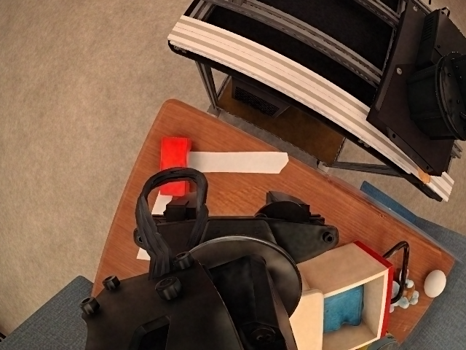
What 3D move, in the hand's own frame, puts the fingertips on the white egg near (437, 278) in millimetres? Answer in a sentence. The displacement from the fingertips to the white egg near (437, 278) in the end-effector frame is 339 mm right, 159 mm down and 63 mm forward.
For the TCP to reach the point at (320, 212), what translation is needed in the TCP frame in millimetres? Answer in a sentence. Relative to the gripper's fingertips, the point at (320, 212) is positioned 105 mm right, 35 mm down and 96 mm forward.
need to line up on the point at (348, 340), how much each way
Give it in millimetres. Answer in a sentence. For a straight-on approach to the point at (348, 340), shift the end effector 143 mm right and 188 mm down.
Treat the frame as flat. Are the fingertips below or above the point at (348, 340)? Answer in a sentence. In the frame, the fingertips are above the point at (348, 340).
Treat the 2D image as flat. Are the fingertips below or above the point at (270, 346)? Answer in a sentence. The fingertips appear above the point at (270, 346) in the 2D image.
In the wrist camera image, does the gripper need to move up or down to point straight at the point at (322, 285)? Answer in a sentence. In my own camera frame, to point at the point at (322, 285) I have to go down.
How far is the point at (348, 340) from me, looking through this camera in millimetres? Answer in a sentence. The point at (348, 340) lies at roughly 212 mm from the camera.
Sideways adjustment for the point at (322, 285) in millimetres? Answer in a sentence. The lateral shift required before the jaws line up with the point at (322, 285) is 89 mm right.
